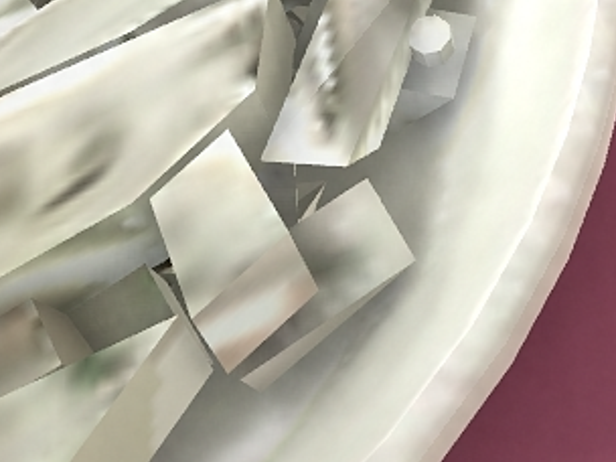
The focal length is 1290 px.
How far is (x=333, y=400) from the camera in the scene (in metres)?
0.138

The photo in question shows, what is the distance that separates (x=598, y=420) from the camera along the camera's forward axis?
154 millimetres

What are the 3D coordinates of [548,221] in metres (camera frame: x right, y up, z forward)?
(0.022, 0.001, 0.120)

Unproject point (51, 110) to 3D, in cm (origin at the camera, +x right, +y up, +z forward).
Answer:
(-3.1, 1.5, 15.8)

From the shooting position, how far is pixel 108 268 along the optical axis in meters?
0.150

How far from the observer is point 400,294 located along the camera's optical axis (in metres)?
0.145

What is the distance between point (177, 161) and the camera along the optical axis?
14.7 centimetres

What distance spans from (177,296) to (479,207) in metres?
0.042

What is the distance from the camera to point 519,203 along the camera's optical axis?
12.7 cm

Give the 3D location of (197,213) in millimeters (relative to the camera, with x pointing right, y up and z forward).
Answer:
(-12, 2, 141)

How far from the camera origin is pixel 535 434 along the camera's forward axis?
0.511 feet

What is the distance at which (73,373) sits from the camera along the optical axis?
133 mm

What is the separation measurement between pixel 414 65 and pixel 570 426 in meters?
0.048

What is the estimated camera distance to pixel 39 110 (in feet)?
0.522
